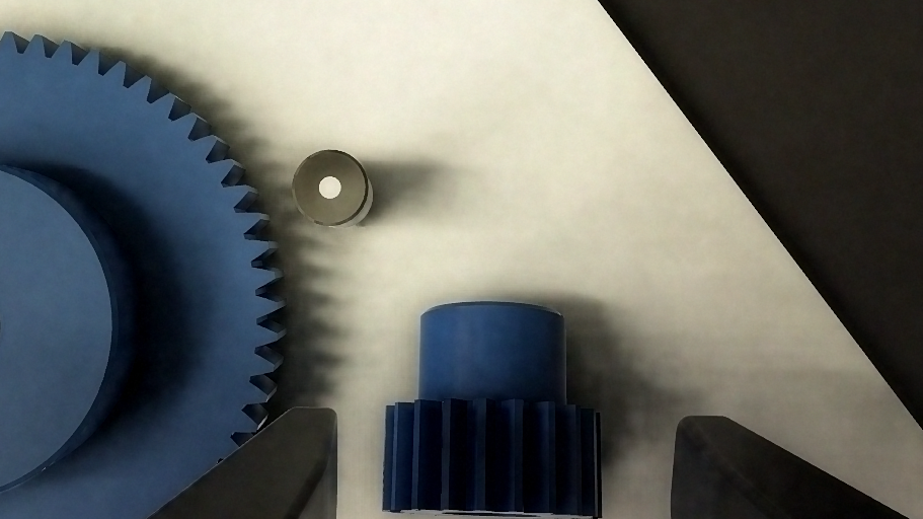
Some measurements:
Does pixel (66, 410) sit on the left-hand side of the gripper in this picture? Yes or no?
yes
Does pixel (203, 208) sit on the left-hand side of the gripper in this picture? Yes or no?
yes
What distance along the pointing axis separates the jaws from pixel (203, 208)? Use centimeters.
Approx. 2.6 cm.
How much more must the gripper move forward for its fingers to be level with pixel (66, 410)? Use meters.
About 0.009 m.
